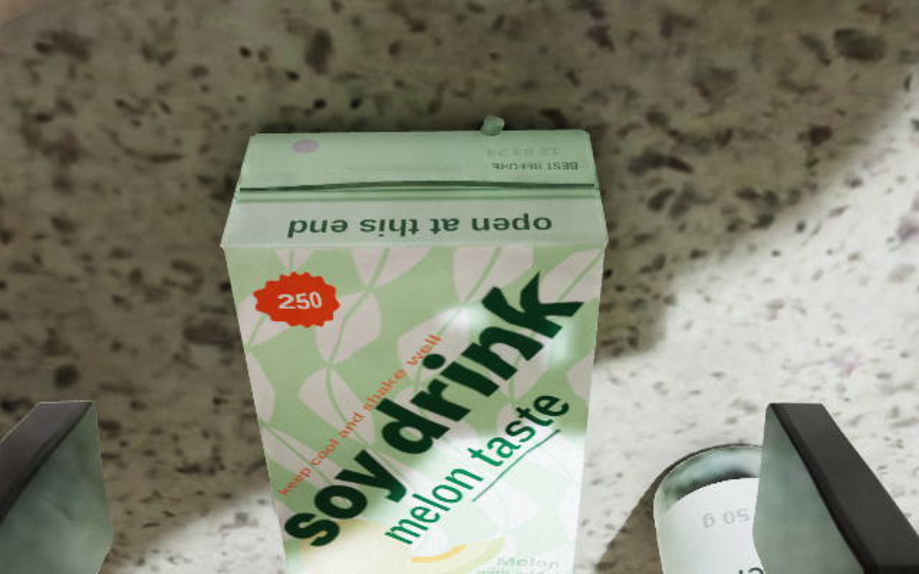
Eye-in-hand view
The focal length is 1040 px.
In image terms, is the green juice box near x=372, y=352 left of the end effector? -> Yes.
Closer to the TCP: point x=71, y=86 or point x=566, y=43? -> The nearer one: point x=566, y=43.
Which side would I find point x=570, y=356 on relative to my fingers, left or right? -> right
how far till the fingertips are even with the green juice box -> I'd say 46 mm.
